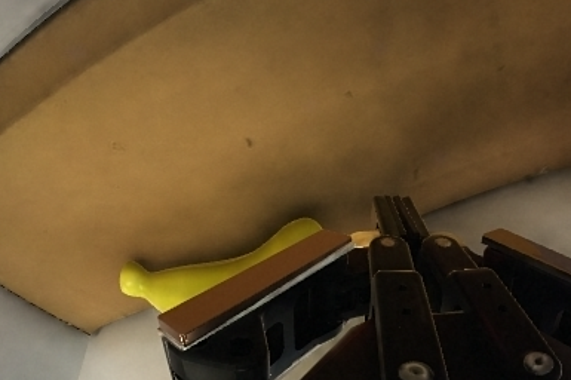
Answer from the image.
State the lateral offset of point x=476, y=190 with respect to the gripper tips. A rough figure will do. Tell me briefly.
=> Estimate: 4 cm to the right.
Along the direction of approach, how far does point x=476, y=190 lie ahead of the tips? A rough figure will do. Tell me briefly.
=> Approx. 2 cm.
